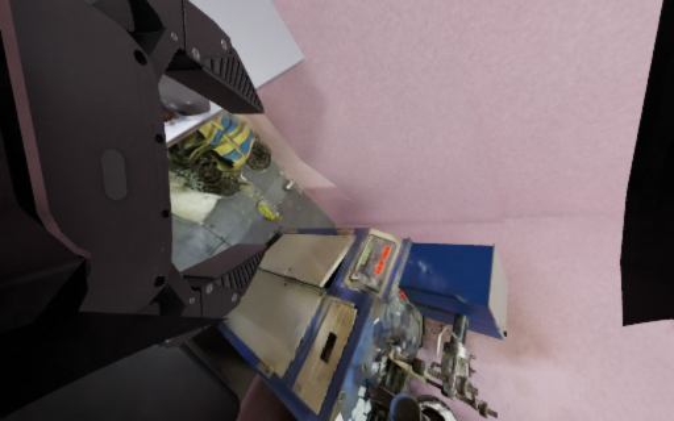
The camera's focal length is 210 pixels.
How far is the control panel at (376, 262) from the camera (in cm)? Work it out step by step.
Physical size ≈ 11.6 cm
Edges: (358, 255), (392, 268)
Apparent size = √((392 − 358)² + (268 − 255)²) = 36 px
Distance from the camera = focal length × physical size / apparent size = 210 × 11.6 / 36 = 67.7 cm
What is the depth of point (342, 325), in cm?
55.5
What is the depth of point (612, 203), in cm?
65.9
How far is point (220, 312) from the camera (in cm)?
12.4
